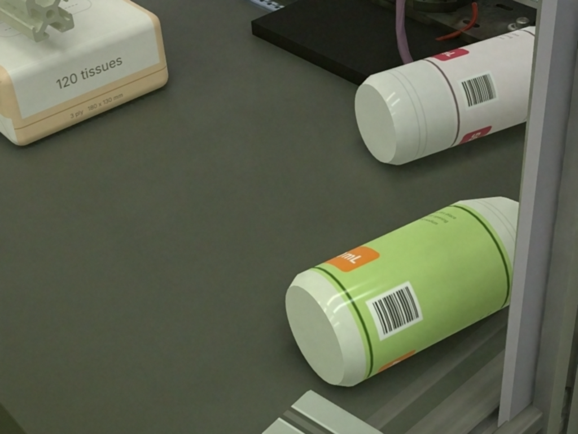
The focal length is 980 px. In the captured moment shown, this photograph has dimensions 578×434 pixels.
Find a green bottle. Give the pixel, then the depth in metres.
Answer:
[419, 283], 0.463 metres

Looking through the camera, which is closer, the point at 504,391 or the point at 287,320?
the point at 504,391

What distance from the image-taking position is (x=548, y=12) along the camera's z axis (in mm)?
336

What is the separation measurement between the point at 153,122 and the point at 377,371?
30.4 centimetres

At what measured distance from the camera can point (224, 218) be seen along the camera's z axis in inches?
23.68

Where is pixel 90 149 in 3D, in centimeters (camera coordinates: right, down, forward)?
(-13.8, -4.7, 67.4)

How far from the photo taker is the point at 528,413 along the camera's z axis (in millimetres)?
463

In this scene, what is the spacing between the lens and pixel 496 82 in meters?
0.616

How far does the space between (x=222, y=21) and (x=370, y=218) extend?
301 millimetres

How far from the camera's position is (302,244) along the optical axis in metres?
0.576

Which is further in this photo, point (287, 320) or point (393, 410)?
point (287, 320)

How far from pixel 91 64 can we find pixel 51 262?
0.552ft

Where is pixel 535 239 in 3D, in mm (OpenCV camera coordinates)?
(101, 9, 398)

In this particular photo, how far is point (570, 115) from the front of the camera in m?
0.369

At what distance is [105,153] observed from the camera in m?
0.669

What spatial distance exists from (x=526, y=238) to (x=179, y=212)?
0.270m

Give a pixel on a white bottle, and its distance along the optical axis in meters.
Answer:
(446, 106), 0.604 meters

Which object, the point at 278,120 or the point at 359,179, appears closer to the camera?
the point at 359,179

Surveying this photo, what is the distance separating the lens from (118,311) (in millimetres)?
540
